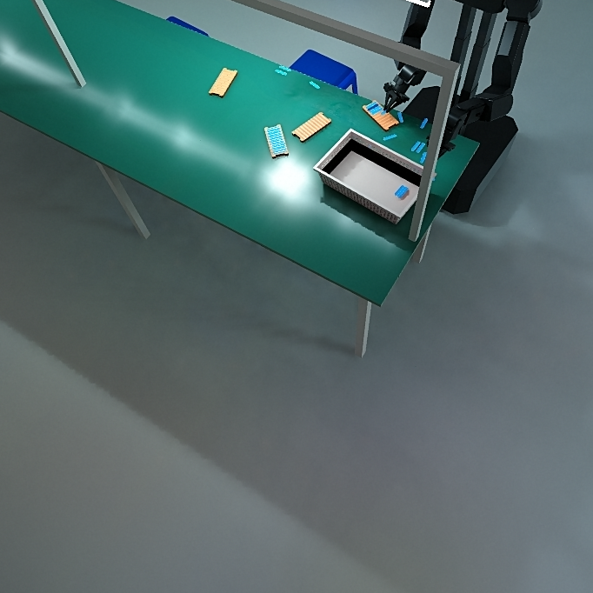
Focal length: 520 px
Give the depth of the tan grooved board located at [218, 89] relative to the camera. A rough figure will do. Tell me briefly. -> About 2.5m from the camera.
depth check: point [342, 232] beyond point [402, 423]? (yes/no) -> No.
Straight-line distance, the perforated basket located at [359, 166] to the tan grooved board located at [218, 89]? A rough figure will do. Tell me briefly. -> About 0.8m apart.
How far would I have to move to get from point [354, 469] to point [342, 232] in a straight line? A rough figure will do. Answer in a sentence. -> I get 1.1m.
